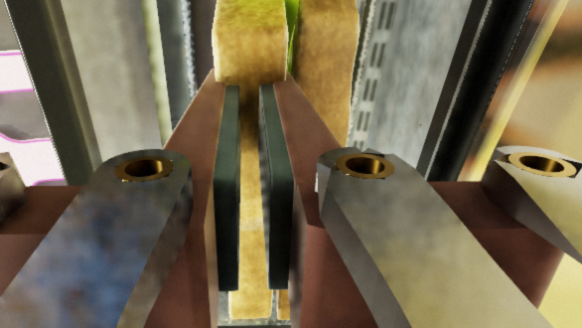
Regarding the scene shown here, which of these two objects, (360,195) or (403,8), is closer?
(360,195)

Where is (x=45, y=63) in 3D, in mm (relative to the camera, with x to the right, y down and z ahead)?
(-92, -38, 147)

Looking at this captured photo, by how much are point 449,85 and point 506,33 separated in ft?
0.104

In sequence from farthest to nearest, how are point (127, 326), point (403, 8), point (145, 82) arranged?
point (145, 82) > point (403, 8) > point (127, 326)

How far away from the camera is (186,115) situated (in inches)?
2.78

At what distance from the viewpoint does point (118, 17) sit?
23.4 cm

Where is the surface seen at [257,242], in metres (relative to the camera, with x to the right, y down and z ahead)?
(-0.011, 0.025, 0.128)

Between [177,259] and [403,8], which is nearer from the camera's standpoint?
[177,259]

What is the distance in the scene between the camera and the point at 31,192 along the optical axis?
44 mm

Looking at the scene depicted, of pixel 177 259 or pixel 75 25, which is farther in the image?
pixel 75 25

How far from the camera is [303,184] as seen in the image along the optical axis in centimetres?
4.9

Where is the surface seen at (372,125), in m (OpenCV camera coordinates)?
(0.057, -0.026, 0.300)

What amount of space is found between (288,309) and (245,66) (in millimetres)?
106

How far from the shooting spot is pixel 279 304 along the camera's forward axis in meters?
0.158

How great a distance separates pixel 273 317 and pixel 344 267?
25.2 centimetres

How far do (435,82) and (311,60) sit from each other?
119 millimetres

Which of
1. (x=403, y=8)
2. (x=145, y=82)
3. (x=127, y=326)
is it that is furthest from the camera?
(x=145, y=82)

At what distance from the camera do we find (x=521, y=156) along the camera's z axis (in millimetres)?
47

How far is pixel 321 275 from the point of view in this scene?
0.043 meters

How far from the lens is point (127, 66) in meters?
0.250

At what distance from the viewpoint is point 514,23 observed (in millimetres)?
148

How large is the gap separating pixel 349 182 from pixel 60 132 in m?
0.162

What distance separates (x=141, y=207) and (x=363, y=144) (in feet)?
0.888
